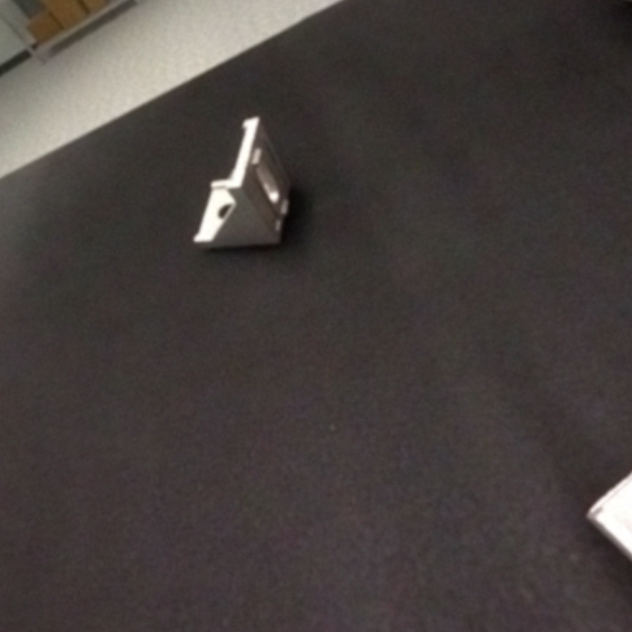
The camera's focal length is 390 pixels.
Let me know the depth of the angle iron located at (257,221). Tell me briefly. Depth: 14.4 cm.
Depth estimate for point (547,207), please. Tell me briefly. Roughly 13.9 cm from the viewpoint.
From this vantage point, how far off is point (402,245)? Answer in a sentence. I'd say 14.7 cm.
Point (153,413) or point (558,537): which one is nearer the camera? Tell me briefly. Should be point (558,537).
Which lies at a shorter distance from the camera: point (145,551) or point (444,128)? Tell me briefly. point (145,551)
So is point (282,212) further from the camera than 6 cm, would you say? yes
